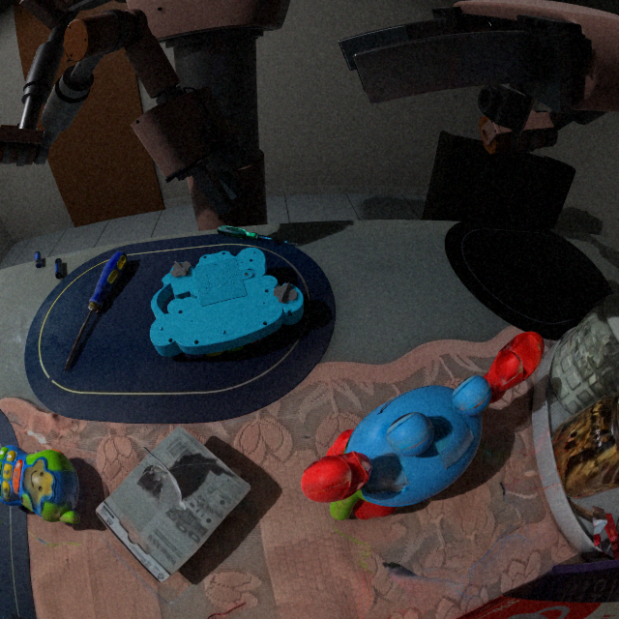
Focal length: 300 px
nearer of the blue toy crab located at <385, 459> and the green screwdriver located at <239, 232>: blue toy crab
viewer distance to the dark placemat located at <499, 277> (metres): 0.421
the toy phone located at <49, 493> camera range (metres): 0.163
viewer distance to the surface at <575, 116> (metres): 0.217
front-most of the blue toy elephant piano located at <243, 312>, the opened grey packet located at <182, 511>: opened grey packet
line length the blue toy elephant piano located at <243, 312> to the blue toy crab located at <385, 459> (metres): 0.204
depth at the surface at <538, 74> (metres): 0.070
